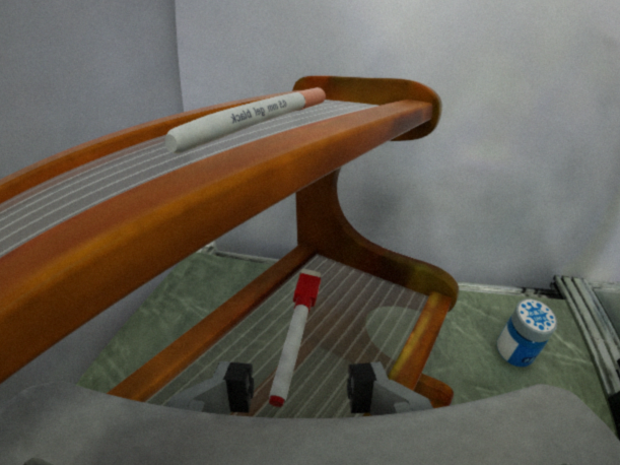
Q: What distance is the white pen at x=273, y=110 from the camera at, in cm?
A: ~12.9 centimeters.
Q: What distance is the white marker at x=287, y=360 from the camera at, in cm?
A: ~16.8 centimeters.
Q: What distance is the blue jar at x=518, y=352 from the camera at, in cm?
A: ~30.5 centimeters.
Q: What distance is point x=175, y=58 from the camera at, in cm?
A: ~42.0 centimeters.
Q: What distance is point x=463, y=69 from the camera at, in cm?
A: ~35.3 centimeters.
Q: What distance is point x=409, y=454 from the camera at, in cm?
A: ~6.2 centimeters.
